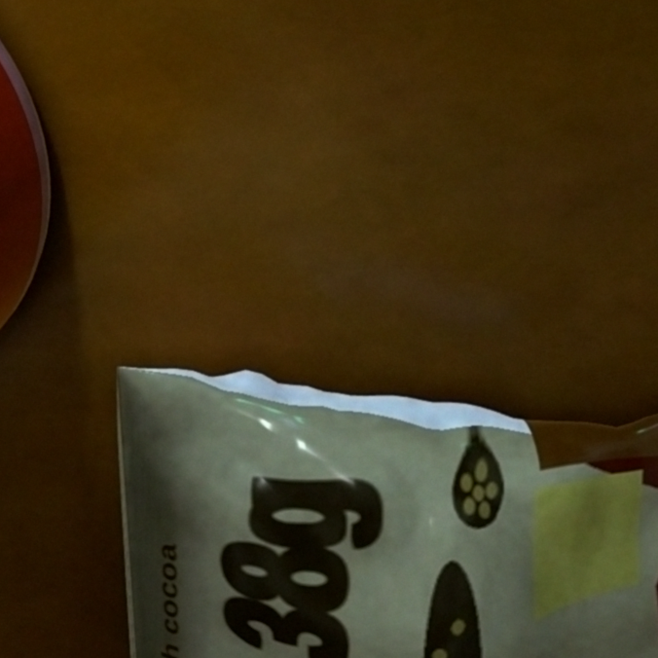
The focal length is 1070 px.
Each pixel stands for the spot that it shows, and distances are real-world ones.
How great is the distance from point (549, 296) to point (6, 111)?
0.06m

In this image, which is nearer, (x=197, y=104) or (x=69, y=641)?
(x=197, y=104)

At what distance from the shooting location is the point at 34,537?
0.14m

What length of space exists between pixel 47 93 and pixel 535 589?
72mm

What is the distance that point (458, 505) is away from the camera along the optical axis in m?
0.10

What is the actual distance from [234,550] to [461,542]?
2.1cm

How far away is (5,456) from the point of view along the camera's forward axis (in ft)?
0.44

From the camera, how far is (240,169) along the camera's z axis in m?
0.12

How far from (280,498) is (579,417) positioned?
4.1 centimetres

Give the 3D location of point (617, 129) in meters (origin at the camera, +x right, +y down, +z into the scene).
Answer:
(0.029, -0.020, 0.109)

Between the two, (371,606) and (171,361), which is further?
(171,361)

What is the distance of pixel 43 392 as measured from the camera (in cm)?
13.1

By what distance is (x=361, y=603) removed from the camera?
0.321 feet

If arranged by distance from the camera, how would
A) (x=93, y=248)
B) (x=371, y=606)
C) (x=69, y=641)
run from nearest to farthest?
1. (x=371, y=606)
2. (x=93, y=248)
3. (x=69, y=641)

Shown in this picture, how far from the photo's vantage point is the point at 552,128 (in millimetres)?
110

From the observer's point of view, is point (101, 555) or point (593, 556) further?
point (101, 555)

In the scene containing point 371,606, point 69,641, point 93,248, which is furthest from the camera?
point 69,641

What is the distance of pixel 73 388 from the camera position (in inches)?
5.11

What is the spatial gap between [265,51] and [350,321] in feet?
0.10

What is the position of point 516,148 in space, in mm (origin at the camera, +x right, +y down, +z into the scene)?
(19, -19, 111)

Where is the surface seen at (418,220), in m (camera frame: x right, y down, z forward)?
(0.010, -0.012, 0.115)

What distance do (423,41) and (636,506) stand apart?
0.05m

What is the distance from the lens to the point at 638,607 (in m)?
0.11
